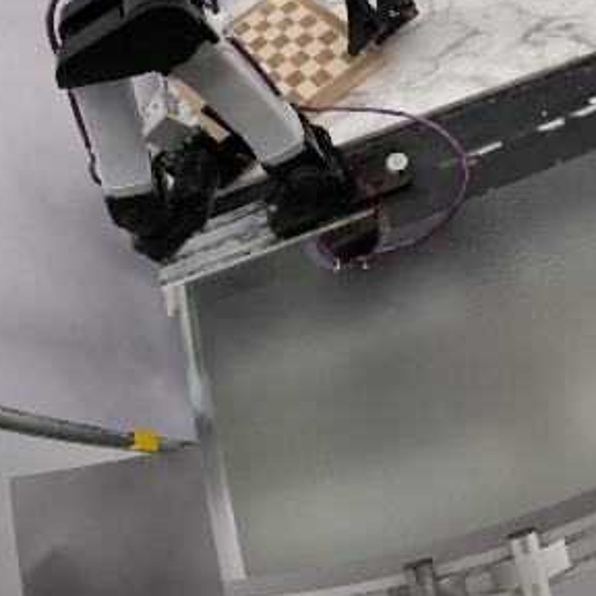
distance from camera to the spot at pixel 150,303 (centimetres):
74
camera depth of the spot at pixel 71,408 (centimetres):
52
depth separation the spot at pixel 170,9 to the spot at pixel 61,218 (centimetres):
24
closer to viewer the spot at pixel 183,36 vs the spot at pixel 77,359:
spot at pixel 183,36
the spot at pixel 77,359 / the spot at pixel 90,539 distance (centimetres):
33
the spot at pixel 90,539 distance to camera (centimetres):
69
